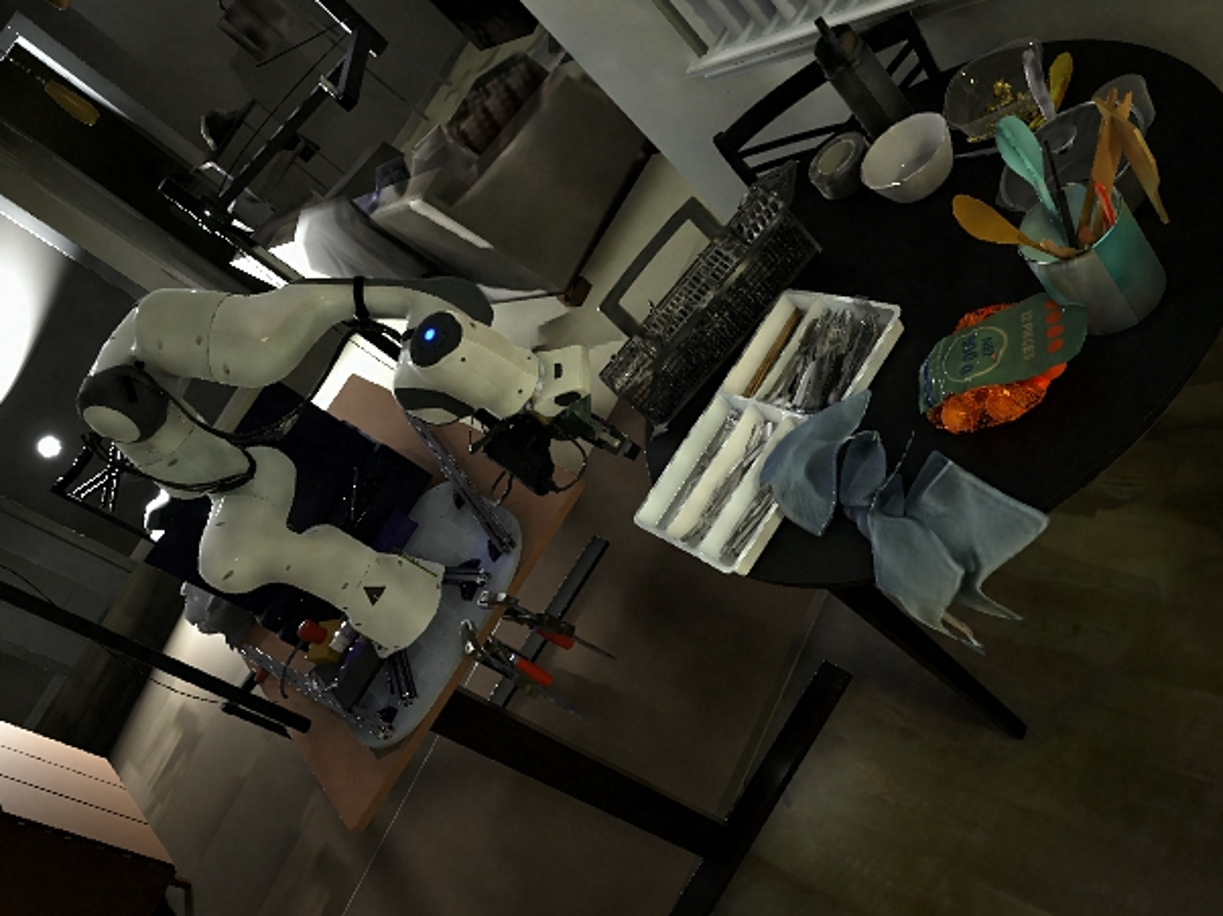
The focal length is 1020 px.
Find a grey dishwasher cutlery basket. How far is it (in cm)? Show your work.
Pixel: (720, 232)
Edge pixels: (610, 389), (776, 199)
Span in the image = √((776 - 610)² + (389 - 199)²) = 252 px
Actual span ≈ 46.4 cm
Depth = focal length · actual span / span in the image = 1020 · 46.4 / 252 = 187.8 cm
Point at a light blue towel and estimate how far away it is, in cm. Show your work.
Pixel: (943, 506)
Edge pixels: (874, 566), (950, 459)
Span in the image = √((950 - 874)² + (566 - 459)²) = 131 px
Actual span ≈ 19.0 cm
Depth = focal length · actual span / span in the image = 1020 · 19.0 / 131 = 147.9 cm
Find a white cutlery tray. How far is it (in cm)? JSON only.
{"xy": [677, 486], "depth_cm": 179.8}
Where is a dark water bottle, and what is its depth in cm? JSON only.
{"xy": [852, 78], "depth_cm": 176.1}
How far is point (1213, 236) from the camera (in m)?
1.32
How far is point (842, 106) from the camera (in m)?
2.24
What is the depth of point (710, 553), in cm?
163.3
